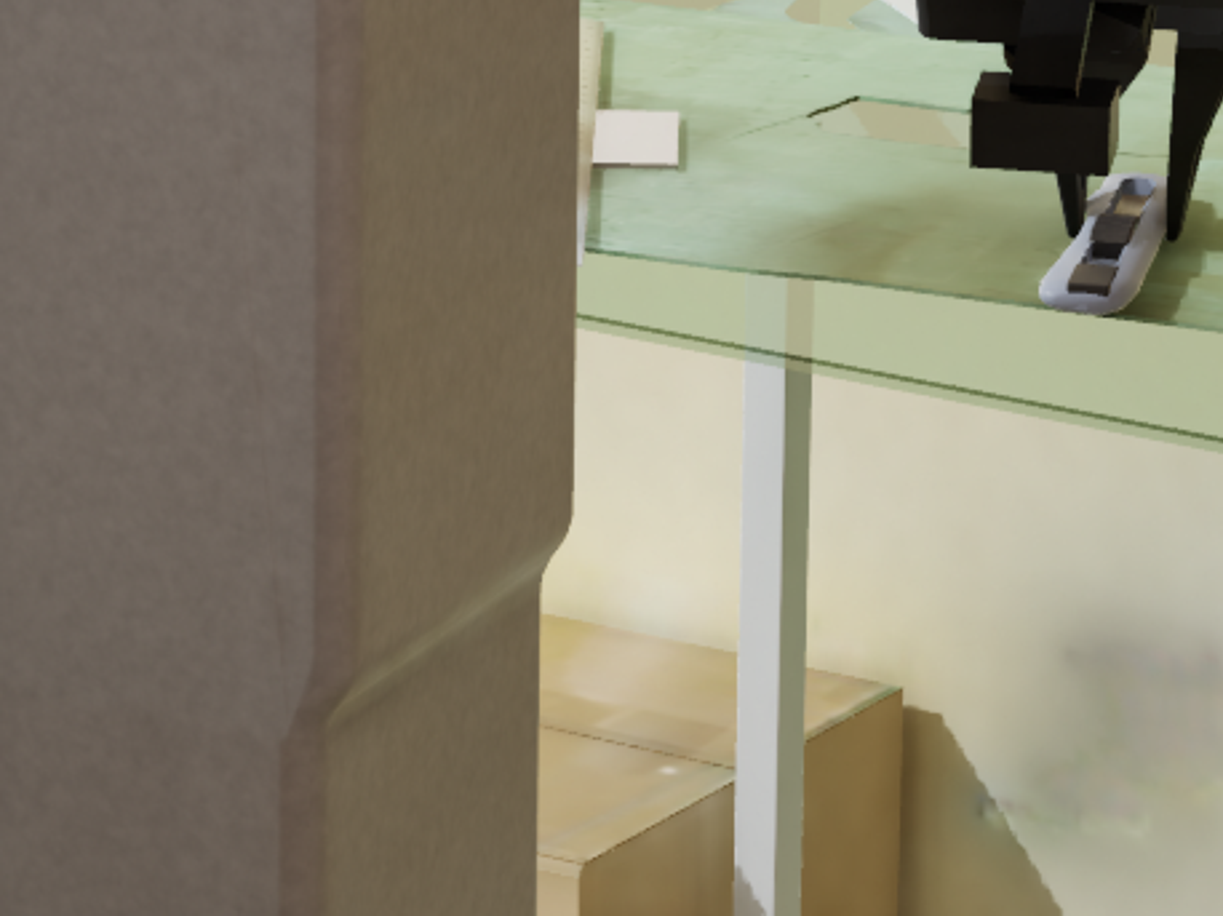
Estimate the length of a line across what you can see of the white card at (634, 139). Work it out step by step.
Physical span: about 2.8 cm
Endpoints: (595, 138), (677, 141)
Span in the image = sqrt((677 - 595)^2 + (141 - 138)^2) = 82 px
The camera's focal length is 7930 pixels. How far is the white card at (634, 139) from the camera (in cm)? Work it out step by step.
Depth = focal length * physical span / span in the image = 7930 * 2.8 / 82 = 270.8 cm
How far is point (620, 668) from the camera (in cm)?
326.4
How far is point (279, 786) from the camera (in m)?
2.092
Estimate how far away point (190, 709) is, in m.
2.095
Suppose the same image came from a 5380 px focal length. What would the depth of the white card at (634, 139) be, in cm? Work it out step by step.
Depth = focal length * physical span / span in the image = 5380 * 2.8 / 82 = 183.7 cm
